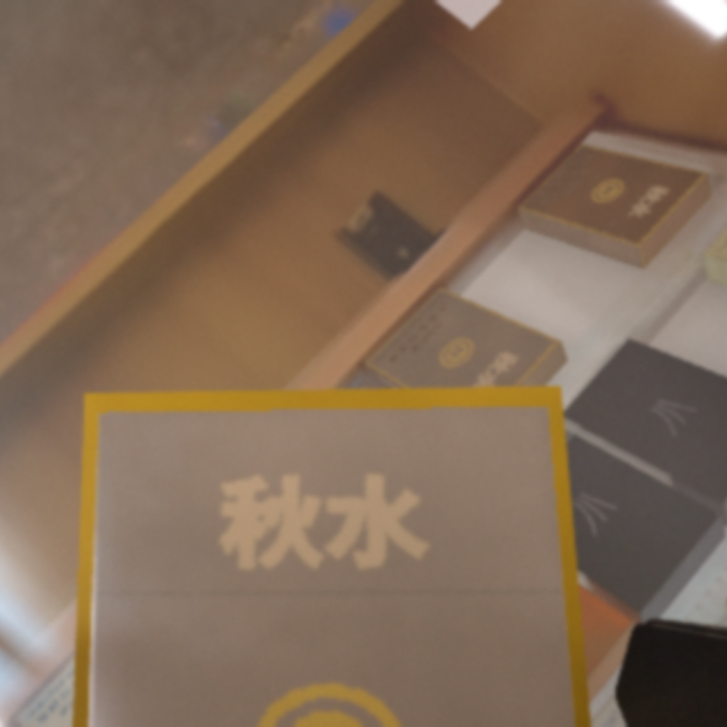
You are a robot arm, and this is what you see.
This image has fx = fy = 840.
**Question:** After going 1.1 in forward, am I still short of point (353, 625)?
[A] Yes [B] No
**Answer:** B

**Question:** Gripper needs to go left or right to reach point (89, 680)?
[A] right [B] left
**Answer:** B

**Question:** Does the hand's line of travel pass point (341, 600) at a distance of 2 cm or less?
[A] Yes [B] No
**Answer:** A

